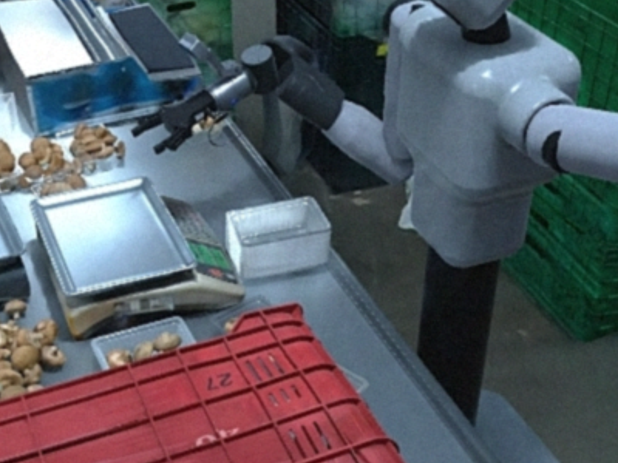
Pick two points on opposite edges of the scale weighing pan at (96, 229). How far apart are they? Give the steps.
Actual span ≈ 24.4 cm
Opposite edges: (46, 250), (174, 220)
Apparent span = sqrt((174 - 46)^2 + (250 - 220)^2) = 131 px
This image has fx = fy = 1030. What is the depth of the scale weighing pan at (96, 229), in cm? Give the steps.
Distance from the camera = focal length * actual span / apparent span = 1030 * 24.4 / 131 = 191.8 cm
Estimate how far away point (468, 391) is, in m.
1.962
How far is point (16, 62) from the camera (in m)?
2.394
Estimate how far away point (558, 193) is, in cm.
286.2
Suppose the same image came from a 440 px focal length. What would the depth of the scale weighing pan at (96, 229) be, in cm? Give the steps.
Distance from the camera = focal length * actual span / apparent span = 440 * 24.4 / 131 = 82.0 cm
